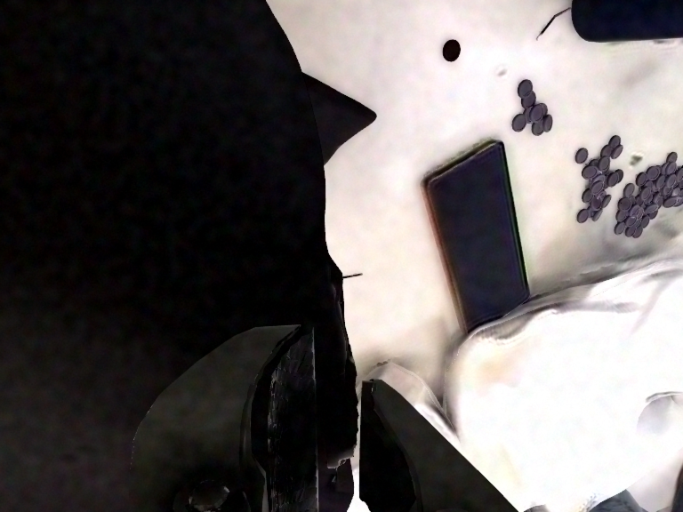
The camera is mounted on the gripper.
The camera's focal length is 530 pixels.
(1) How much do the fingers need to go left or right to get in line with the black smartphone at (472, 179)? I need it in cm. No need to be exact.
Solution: 10 centimeters right
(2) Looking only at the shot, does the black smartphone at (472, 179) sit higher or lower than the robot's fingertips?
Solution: higher
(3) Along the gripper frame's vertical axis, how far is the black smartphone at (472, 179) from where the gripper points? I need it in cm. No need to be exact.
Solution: 3 centimeters down
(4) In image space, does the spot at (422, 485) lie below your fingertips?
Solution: yes
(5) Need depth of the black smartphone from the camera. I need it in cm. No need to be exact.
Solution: 41 centimeters
